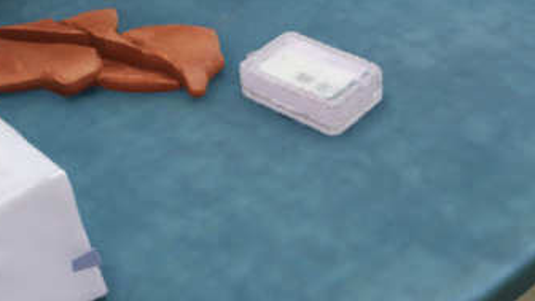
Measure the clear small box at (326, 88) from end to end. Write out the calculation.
True size ≈ 9.8 cm
Edge pixels: (246, 57), (372, 107)
Size in the image = √((372 − 246)² + (107 − 57)²) = 136 px
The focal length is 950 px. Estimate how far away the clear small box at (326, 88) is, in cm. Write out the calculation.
Depth = focal length × true size ÷ size in the image = 950 × 9.8 ÷ 136 = 68.5 cm
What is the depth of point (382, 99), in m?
0.678
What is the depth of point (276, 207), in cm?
59.4
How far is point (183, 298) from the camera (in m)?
0.538
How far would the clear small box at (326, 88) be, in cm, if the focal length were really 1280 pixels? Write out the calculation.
Depth = focal length × true size ÷ size in the image = 1280 × 9.8 ÷ 136 = 92.2 cm
